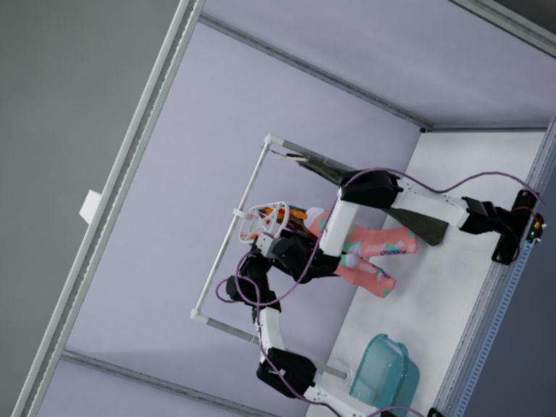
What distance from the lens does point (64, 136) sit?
3.216 m

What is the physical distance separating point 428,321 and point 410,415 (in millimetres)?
270

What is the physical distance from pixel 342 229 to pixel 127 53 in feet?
6.497

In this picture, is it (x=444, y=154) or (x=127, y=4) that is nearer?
(x=444, y=154)

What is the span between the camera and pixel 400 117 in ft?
8.006

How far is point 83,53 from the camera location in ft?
10.496

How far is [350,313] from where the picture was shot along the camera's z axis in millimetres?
2423

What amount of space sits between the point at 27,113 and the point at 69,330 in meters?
2.228

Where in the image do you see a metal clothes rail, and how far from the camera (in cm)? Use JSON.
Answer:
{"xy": [200, 301], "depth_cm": 203.1}

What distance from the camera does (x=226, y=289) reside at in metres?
1.928

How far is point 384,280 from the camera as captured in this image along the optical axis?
209.3cm

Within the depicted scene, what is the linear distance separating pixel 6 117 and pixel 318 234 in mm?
1871

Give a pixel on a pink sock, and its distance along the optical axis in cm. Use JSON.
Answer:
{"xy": [370, 281], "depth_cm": 208.8}

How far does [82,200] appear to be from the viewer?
326.9cm

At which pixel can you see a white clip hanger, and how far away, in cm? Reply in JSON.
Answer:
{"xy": [287, 211], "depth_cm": 195.6}

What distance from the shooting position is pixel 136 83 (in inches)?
128.95

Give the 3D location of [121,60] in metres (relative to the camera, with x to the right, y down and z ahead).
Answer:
(-0.758, -0.719, 3.247)

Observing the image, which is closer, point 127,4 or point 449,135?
point 449,135

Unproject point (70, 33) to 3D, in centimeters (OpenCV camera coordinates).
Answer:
(-98.6, -83.1, 317.5)

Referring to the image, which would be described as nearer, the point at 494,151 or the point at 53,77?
the point at 494,151
